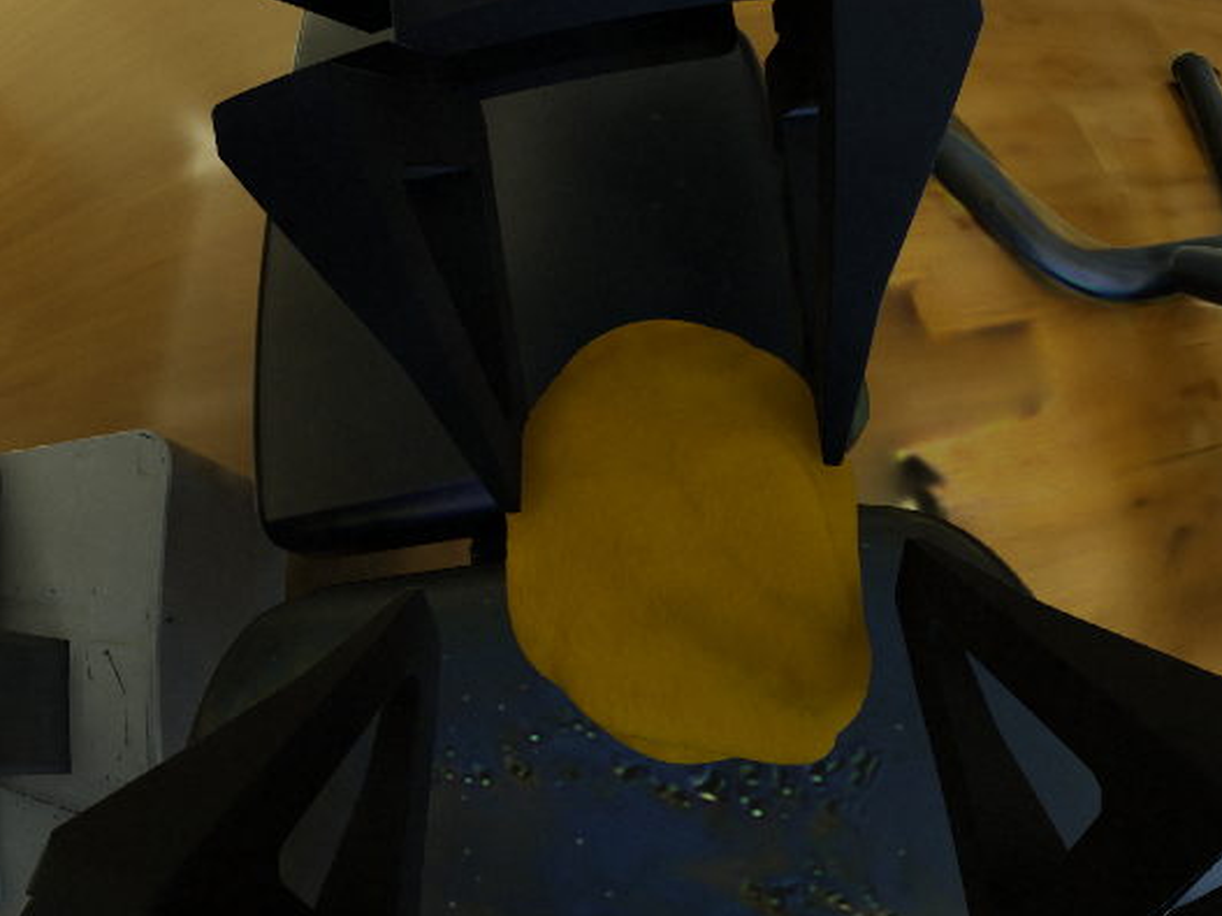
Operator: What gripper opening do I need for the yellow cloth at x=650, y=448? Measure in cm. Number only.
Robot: 5.9
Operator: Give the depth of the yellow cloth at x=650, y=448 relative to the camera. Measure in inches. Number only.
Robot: 4.5
